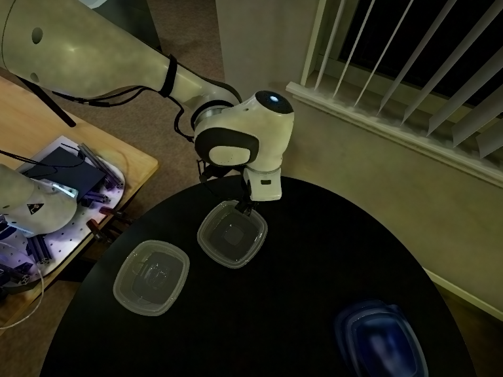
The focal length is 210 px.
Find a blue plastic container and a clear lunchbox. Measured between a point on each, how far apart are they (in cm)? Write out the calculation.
Blue plastic container: pixel (352, 307), depth ≈ 54.9 cm
Clear lunchbox: pixel (152, 288), depth ≈ 58.2 cm
Offset in the image plane ≈ 54.7 cm
Depth offset = 58.2 - 54.9 = 3.3 cm
Distance = sqrt(offset in the image plane^2 + depth offset^2) = sqrt(54.7^2 + 3.3^2) = 54.8 cm
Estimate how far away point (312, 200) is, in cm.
71.6
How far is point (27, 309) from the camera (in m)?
1.219
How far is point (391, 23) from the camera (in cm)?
62.3
